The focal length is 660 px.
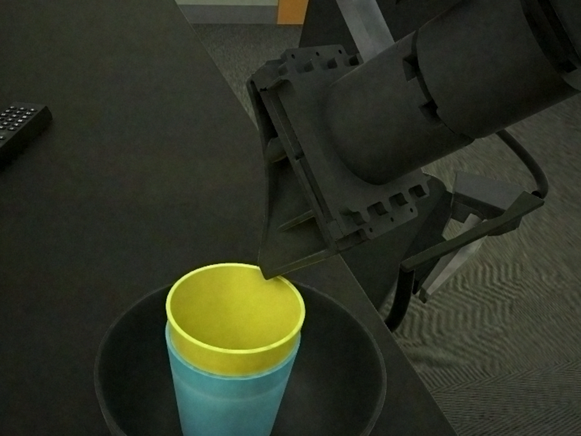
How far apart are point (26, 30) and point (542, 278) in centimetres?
149.1

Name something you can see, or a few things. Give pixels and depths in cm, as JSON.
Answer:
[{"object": "blue cup", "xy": [254, 408], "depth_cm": 36.9}, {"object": "yellow cup", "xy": [247, 325], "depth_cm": 41.9}]

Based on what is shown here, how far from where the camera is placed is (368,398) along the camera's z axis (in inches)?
16.03

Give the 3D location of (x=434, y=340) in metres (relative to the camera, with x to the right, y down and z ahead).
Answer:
(0.354, 0.300, 1.613)

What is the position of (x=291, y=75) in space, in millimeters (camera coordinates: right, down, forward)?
(1, -66, 305)

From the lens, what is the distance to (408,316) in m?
1.678

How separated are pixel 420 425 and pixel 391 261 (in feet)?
2.142

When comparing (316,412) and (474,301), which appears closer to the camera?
(316,412)

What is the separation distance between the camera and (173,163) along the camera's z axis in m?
0.725

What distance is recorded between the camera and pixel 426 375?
1.508 metres

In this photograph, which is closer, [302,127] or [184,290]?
[302,127]

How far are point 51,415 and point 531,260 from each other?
175.9 cm

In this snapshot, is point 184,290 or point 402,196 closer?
point 402,196

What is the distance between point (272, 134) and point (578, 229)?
6.631ft

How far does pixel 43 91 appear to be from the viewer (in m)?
0.851

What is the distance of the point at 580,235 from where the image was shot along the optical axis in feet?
6.885

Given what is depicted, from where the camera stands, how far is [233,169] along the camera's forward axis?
727 millimetres

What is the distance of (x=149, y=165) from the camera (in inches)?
28.18
